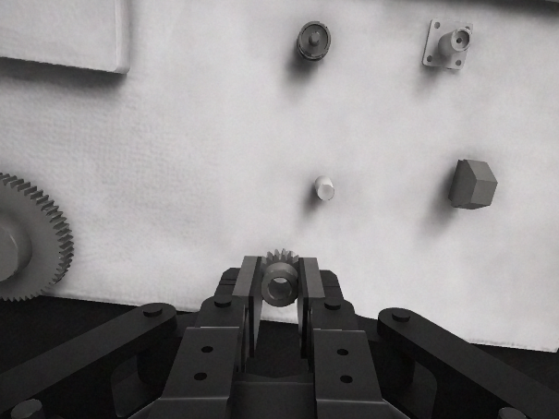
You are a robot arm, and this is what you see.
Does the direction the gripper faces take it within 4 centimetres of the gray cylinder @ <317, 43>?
No
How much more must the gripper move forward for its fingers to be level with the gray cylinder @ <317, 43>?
Approx. 3.8 centimetres.
